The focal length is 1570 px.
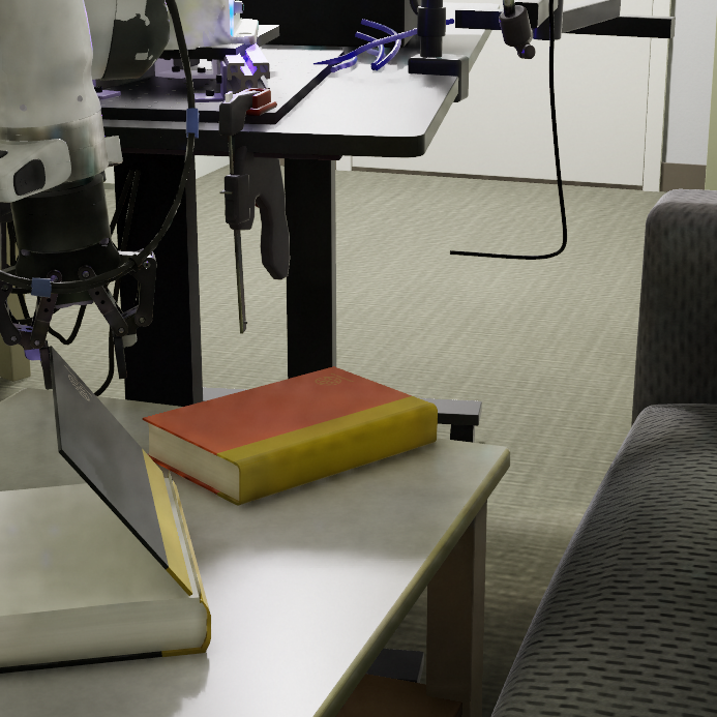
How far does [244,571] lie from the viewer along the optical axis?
1293 mm

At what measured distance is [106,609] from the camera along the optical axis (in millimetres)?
1139

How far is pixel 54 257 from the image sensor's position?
124.9cm

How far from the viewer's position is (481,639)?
5.277ft

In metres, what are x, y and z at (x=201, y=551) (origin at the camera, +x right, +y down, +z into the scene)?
(-0.134, 0.164, 1.329)

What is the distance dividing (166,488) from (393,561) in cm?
20.3

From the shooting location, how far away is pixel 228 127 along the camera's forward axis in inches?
62.56

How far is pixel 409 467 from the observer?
1510 millimetres

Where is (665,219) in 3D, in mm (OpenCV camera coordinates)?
(347, -157, 1772)

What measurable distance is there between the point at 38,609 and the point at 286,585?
22.1 cm

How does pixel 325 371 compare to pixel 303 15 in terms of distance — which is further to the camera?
pixel 303 15

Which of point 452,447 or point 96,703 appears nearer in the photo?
point 96,703

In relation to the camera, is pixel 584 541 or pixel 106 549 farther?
pixel 584 541

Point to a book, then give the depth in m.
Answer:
(108,581), 1.173 m

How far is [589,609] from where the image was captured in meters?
1.305

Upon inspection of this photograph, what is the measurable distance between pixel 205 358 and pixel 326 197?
0.705m

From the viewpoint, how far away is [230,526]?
1379 millimetres

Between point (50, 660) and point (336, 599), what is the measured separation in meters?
0.234
